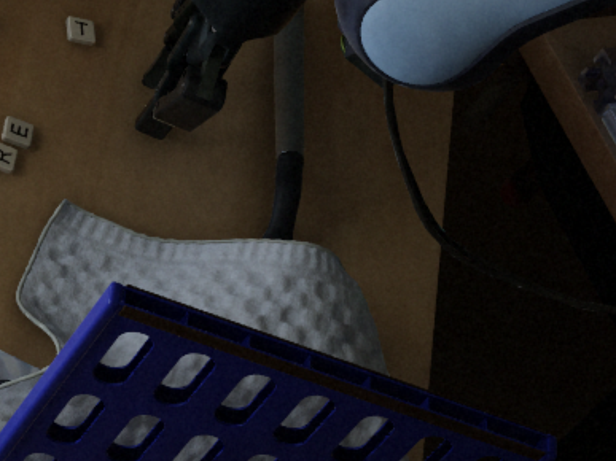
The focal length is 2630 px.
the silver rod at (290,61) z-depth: 5.9 feet
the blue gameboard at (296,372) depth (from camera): 4.4 feet
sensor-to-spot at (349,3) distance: 4.8 feet
